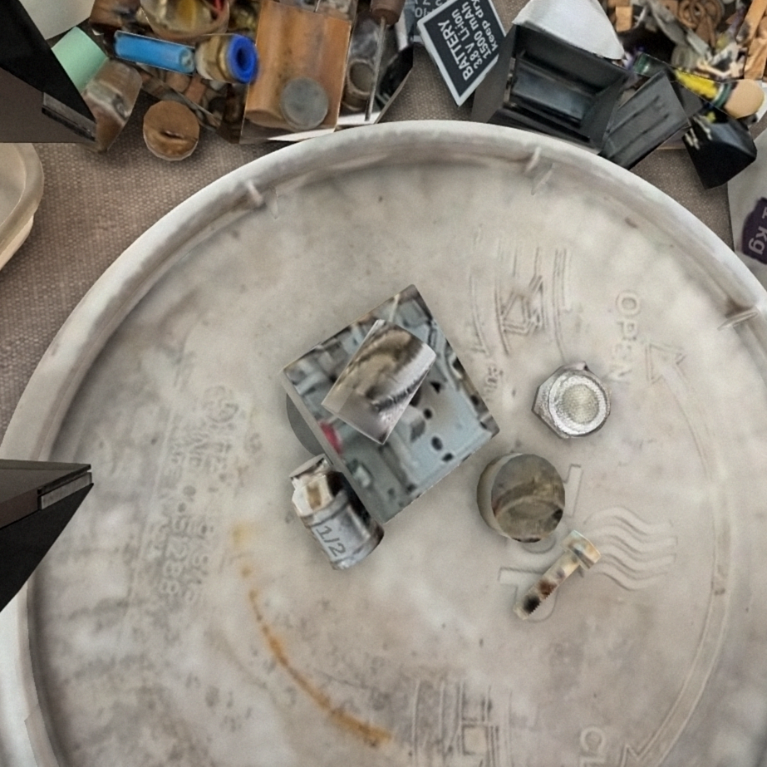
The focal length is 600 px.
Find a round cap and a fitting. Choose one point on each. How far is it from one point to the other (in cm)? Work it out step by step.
Round cap: pixel (526, 482), depth ≈ 29.7 cm
Fitting: pixel (234, 58), depth ≈ 28.0 cm
Offset across the image ≈ 24.8 cm
Depth offset = 29.7 - 28.0 = 1.7 cm
Distance = sqrt(offset across the image^2 + depth offset^2) = sqrt(24.8^2 + 1.7^2) = 24.9 cm
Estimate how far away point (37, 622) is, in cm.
25.2
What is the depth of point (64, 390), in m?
0.257
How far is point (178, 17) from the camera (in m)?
0.282
